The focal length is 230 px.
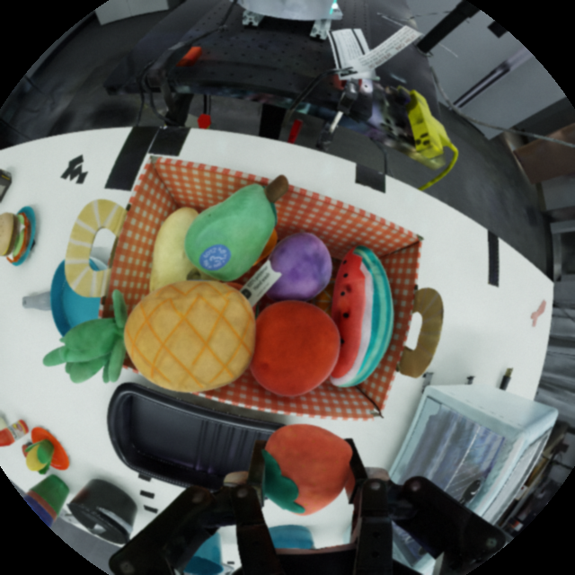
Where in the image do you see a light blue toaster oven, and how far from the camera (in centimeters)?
(445,424), 21.5 centimeters

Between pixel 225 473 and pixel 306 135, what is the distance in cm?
138.1

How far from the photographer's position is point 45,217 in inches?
8.27

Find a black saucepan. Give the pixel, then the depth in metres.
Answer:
(129, 499), 0.212 metres

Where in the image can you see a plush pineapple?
[215,322]

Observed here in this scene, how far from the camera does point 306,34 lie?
222 millimetres

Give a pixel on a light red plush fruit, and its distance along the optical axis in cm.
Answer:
(324,456), 9.0 cm

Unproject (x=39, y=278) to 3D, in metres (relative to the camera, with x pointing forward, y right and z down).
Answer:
(0.209, -0.378, -0.013)

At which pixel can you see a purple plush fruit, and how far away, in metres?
[295,251], 0.194 metres

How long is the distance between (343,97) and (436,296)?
0.755 feet

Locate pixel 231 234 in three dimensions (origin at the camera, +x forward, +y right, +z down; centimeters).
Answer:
(15.1, -3.8, -3.6)

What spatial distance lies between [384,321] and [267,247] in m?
0.123

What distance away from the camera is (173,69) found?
190 mm

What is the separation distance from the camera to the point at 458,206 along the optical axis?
125.9 cm

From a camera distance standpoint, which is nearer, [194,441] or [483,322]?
[194,441]

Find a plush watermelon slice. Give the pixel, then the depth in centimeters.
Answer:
(358, 332), 18.0 centimeters

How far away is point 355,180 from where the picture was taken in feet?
0.954

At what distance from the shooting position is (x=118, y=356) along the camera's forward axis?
0.427 ft

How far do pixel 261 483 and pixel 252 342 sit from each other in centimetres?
9.5

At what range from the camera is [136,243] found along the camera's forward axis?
0.171 meters

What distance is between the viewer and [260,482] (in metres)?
0.081

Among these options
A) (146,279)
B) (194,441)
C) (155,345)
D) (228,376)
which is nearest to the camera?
(155,345)

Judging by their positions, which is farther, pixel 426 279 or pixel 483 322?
pixel 483 322
